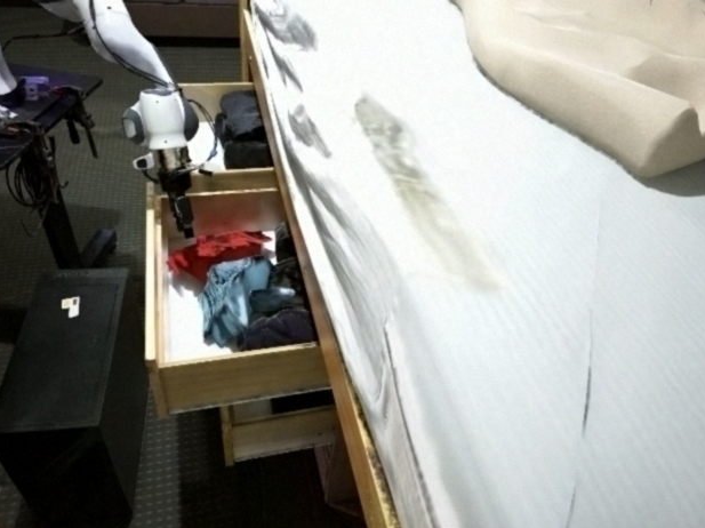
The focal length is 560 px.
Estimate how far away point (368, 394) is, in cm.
74.4
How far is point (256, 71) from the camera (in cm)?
168.7
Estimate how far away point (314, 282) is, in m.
1.02
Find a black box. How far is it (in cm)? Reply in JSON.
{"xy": [99, 377], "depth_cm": 135.8}
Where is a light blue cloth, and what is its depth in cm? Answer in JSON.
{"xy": [248, 280], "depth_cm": 135.1}
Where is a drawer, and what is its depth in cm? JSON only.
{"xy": [275, 431], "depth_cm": 137.5}
